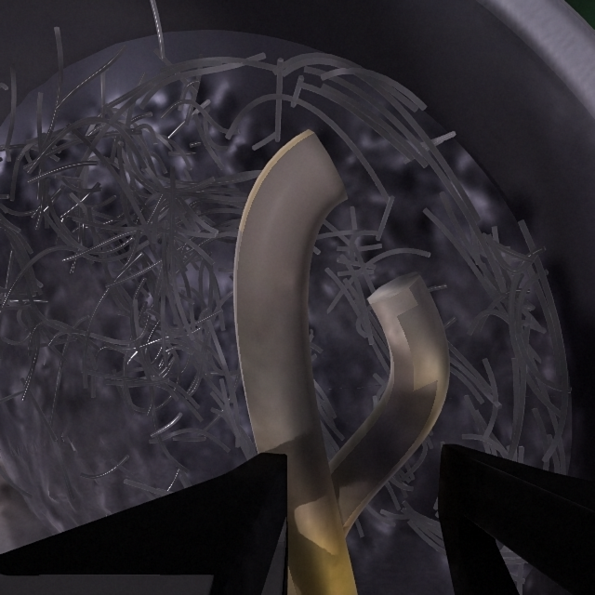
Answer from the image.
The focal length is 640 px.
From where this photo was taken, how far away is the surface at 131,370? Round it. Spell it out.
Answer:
eleven inches
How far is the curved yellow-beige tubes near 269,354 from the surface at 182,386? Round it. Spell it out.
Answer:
eight inches
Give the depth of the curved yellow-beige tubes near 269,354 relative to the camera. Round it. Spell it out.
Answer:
four inches
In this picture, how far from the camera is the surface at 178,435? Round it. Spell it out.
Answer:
twelve inches
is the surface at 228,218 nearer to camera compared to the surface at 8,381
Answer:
yep
